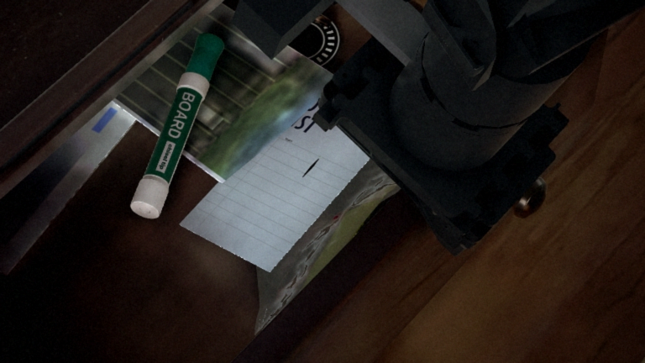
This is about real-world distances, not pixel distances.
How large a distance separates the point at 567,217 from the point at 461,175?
2.737ft

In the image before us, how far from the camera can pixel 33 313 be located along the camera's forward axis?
793 millimetres

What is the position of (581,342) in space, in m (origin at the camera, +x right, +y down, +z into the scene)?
(0.249, 0.155, 1.387)

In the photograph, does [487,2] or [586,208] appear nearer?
[487,2]

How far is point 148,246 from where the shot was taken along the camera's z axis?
81.4 centimetres

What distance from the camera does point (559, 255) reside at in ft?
4.726

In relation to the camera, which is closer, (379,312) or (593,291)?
(379,312)

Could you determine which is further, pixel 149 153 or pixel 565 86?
pixel 149 153

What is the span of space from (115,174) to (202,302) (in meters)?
0.103

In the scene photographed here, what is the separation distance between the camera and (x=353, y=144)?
2.710ft

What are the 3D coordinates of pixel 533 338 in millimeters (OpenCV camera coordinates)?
(204, 151, 1392)

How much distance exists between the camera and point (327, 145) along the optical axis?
83.0cm

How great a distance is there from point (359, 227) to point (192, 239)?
0.105 metres

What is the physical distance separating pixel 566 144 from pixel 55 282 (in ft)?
1.019

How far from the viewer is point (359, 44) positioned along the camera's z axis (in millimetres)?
888

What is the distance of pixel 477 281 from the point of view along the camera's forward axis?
1.429 m

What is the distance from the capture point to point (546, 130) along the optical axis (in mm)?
673
